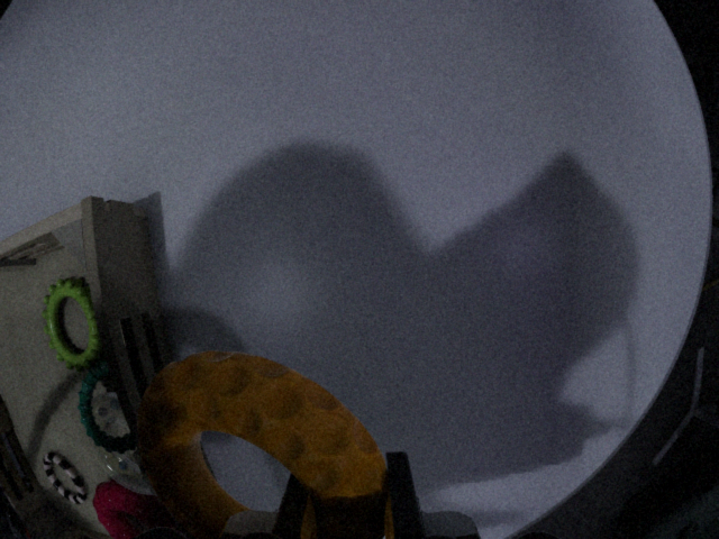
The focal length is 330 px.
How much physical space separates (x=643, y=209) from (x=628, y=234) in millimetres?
28

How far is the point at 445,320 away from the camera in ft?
0.596

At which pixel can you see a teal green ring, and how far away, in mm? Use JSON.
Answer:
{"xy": [85, 398], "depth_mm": 153}

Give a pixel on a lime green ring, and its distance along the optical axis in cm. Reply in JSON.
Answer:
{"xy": [64, 350], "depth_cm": 16.5}

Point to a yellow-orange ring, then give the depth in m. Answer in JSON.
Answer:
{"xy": [273, 393], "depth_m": 0.073}

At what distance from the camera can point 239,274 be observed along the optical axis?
179 millimetres

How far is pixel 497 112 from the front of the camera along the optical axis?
0.175m

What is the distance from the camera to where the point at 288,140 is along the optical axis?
0.573 ft

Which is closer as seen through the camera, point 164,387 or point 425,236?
point 164,387

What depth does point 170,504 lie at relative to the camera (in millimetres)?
78

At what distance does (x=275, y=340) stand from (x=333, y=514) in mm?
123

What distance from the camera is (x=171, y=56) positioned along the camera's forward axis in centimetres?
16.9

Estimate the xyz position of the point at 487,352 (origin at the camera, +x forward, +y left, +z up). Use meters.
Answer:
(0.183, -0.077, -0.050)

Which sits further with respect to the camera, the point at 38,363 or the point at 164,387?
the point at 38,363

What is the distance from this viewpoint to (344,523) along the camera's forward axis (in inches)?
2.62

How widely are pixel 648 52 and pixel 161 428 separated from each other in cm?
42.2

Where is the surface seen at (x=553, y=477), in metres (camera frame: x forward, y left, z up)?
(0.191, -0.152, -0.164)

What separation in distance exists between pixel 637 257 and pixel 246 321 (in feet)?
0.894

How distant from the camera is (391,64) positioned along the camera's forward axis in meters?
0.173
